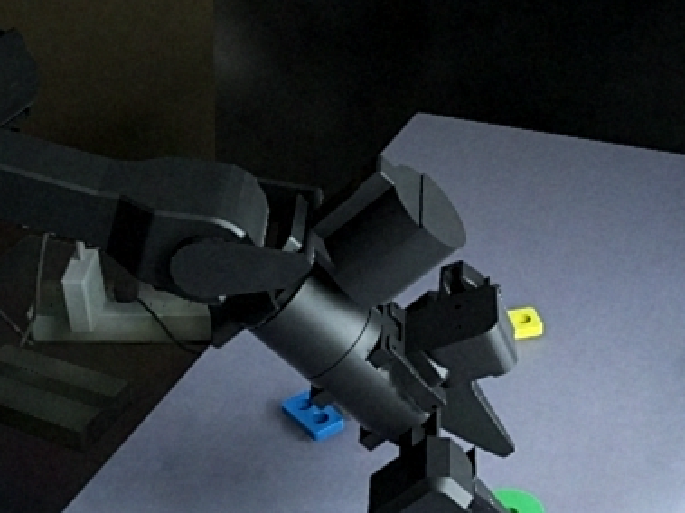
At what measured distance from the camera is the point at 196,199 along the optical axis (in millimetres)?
791

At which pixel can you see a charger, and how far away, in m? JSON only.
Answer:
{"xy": [76, 288], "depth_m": 1.310}

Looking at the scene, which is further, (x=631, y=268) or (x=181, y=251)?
(x=631, y=268)

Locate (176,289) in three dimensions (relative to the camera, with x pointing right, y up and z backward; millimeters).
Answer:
(-90, -18, -803)

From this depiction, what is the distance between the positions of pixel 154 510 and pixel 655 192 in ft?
1.79

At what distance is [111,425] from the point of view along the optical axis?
1269 millimetres

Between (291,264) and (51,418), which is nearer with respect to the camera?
(291,264)

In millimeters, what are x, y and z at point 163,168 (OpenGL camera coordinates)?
(-98, 48, -813)

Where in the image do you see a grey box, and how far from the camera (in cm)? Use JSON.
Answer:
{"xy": [29, 407], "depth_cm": 126.0}

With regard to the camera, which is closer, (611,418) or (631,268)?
(611,418)

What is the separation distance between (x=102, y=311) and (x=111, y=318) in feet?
0.04

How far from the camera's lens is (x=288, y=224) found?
80.5cm

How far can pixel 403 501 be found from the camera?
79.6cm

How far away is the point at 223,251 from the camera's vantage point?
2.556ft

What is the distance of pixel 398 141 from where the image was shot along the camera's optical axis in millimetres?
1395

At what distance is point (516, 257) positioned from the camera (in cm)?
121.5

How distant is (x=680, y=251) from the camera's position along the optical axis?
120.6 cm

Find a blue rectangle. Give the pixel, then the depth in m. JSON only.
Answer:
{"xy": [308, 419], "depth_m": 1.043}

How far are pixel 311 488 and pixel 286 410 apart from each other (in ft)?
0.26

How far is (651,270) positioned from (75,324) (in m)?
0.51
